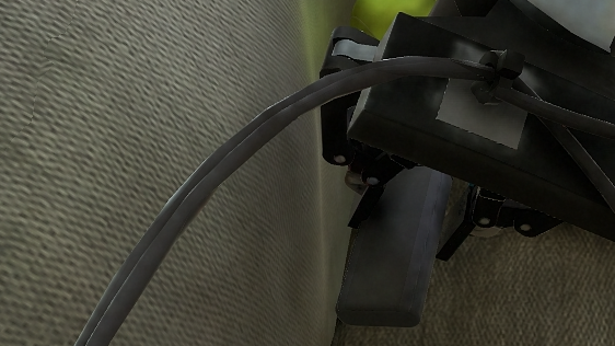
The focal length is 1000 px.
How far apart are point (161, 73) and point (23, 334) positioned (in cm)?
11.9

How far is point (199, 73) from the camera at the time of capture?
40.3cm

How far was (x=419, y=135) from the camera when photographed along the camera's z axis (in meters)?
0.293

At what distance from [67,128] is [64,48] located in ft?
0.101

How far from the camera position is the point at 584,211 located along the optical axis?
303 millimetres

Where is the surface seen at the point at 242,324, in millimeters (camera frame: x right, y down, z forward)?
(-26, 61, 400)

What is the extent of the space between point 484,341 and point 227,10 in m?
0.222

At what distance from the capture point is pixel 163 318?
0.355 m

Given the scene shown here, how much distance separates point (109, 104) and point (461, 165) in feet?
0.432

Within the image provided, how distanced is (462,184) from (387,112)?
1.045 ft

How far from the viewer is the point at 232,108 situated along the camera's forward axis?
41.7 cm

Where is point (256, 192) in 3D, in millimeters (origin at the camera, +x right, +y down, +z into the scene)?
(-22, 8, 424)

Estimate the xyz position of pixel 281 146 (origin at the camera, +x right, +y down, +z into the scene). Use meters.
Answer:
(-0.012, -0.012, 0.451)

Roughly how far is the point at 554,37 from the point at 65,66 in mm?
167

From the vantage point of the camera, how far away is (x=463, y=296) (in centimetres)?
54.4

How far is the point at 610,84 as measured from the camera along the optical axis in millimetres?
316

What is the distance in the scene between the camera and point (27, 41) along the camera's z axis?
0.344 metres

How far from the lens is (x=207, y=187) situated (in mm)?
222
